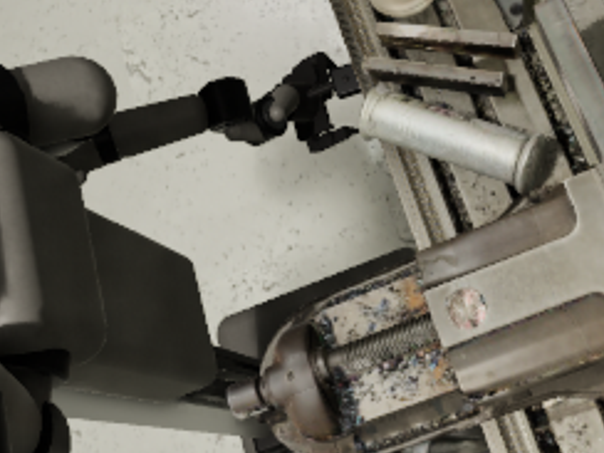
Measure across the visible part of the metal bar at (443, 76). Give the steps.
True size ≈ 15.2 cm
Opposite edges: (361, 66), (506, 85)
Apparent size = √((506 − 361)² + (85 − 66)²) = 146 px
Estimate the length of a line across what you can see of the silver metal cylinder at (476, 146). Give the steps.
True size ≈ 18.3 cm
Opposite edges: (361, 109), (542, 167)
Apparent size = √((542 − 361)² + (167 − 109)²) = 190 px
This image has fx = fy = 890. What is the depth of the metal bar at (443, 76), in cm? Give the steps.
Distance = focal length × true size ÷ apparent size = 890 × 15.2 ÷ 146 = 92.7 cm
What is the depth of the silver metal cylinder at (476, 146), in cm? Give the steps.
Distance = focal length × true size ÷ apparent size = 890 × 18.3 ÷ 190 = 85.7 cm
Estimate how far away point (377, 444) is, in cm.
81.1
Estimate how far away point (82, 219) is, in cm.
81.0
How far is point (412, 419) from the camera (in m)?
0.81
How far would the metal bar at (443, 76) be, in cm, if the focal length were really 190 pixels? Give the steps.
Distance = focal length × true size ÷ apparent size = 190 × 15.2 ÷ 146 = 19.8 cm
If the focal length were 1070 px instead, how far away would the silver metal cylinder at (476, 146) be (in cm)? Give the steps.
Distance = focal length × true size ÷ apparent size = 1070 × 18.3 ÷ 190 = 103.1 cm
